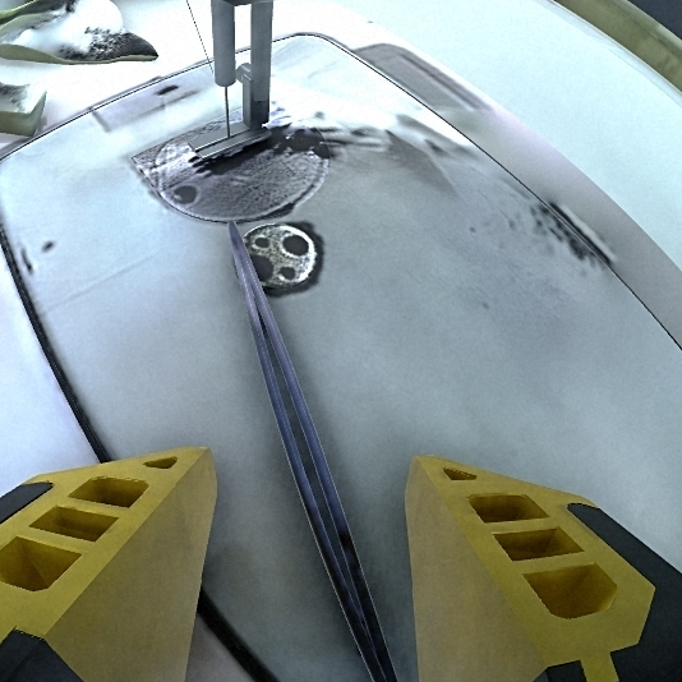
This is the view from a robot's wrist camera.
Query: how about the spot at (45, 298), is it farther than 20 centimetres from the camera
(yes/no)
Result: no
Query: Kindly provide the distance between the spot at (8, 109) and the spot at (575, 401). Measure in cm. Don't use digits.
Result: twenty-four centimetres
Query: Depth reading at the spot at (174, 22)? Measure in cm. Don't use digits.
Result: twenty centimetres
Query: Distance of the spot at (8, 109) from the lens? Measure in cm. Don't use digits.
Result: fourteen centimetres
